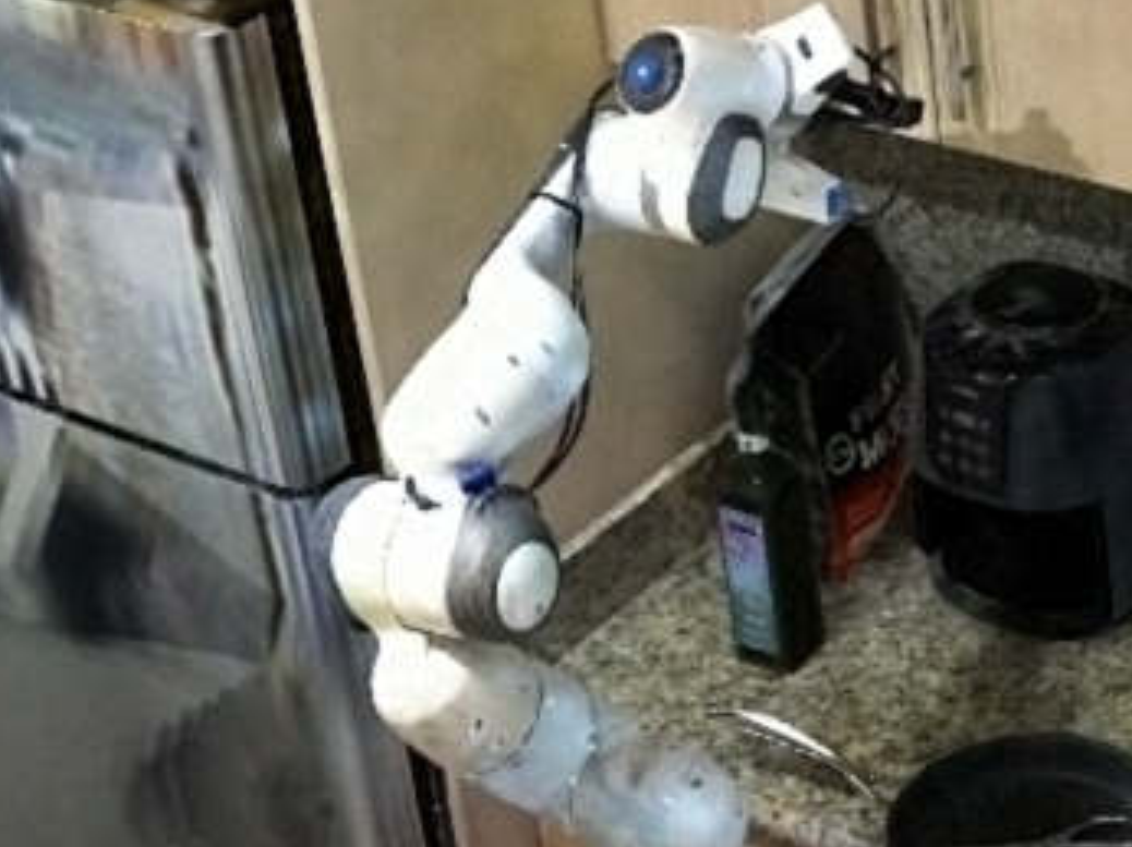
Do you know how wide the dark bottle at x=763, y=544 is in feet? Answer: 0.3 ft
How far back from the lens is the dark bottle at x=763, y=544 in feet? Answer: 11.0 ft
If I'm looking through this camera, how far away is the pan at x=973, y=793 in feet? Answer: 10.6 ft
